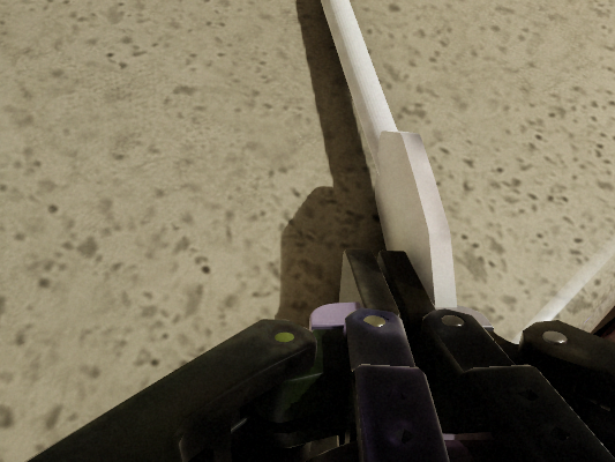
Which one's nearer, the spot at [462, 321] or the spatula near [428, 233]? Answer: The spot at [462, 321] is nearer.
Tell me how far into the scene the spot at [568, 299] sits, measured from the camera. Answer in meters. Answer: 0.192 m, roughly.
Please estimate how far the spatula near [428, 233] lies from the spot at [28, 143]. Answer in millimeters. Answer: Around 127 mm, point to point.
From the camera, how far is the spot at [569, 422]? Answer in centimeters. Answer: It's 9.4 cm away.
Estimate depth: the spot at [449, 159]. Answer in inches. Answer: It's 8.5 in away.
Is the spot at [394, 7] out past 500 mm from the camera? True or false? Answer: False.
